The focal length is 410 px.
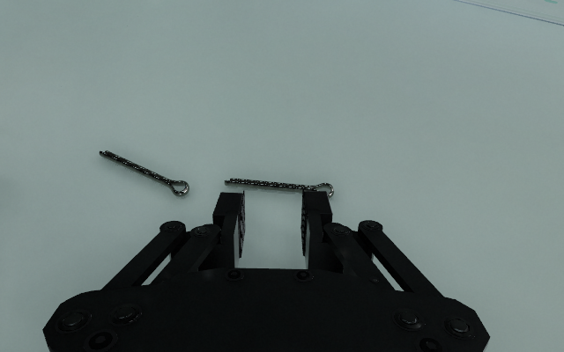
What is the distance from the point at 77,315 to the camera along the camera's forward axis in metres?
0.085

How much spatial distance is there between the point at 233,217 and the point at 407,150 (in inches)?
4.67

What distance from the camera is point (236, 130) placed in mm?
221

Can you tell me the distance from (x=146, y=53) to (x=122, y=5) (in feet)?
0.188

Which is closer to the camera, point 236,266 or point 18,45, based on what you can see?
point 236,266

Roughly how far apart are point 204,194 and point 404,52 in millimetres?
156

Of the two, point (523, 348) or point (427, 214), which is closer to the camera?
point (523, 348)

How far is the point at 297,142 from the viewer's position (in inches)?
8.54

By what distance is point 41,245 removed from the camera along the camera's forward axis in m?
0.183

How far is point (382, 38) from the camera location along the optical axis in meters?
0.267

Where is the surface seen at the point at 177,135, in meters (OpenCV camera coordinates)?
(-0.056, -0.021, 0.219)

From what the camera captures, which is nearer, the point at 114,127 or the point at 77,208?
the point at 77,208

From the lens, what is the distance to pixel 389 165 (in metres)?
0.208

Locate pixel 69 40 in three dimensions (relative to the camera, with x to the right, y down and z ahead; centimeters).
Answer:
(-13.7, -8.8, 26.5)

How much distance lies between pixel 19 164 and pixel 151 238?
0.085 m

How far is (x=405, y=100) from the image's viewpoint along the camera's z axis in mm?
234

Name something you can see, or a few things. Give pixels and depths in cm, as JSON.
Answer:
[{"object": "silver cotter pin", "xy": [279, 187], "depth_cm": 19.7}]

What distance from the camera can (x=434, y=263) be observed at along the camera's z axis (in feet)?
0.584
